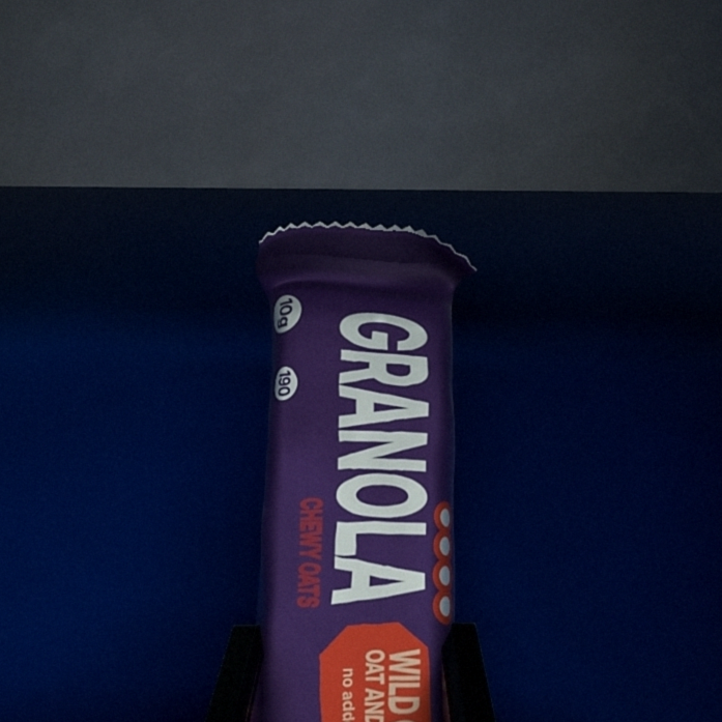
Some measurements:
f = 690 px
> If I'm looking through this camera, how far away is the surface at <34, 406>?
A) 24.1 centimetres B) 51.4 centimetres C) 109.8 centimetres
A)
> If I'm looking through this camera, how far away is the surface at <73, 178>?
A) 22.4 centimetres B) 13.4 centimetres C) 62.2 centimetres D) 37.3 centimetres
D)
> If I'm looking through this camera, how far away is the purple snack bar at <366, 367>?
A) 34.9 centimetres B) 55.8 centimetres C) 13.7 centimetres D) 21.9 centimetres
C)
> If I'm looking through this camera, how far away is the surface at <575, 243>?
A) 58.2 centimetres B) 31.8 centimetres
B)
> If I'm looking through this camera, how far away is the surface at <180, 223>?
A) 34.2 centimetres B) 11.7 centimetres C) 20.0 centimetres
A)
> If I'm looking through this camera, how far away is the surface at <367, 571>?
A) 4.2 centimetres B) 2.5 centimetres C) 7.2 centimetres D) 12.4 centimetres
D)
> Give me the range from the camera to the surface at <701, 222>.
A) 62.3 centimetres B) 9.4 centimetres C) 17.7 centimetres D) 33.2 centimetres
D)
> Range to the surface at <268, 117>?
A) 34.5 centimetres B) 17.2 centimetres
A)
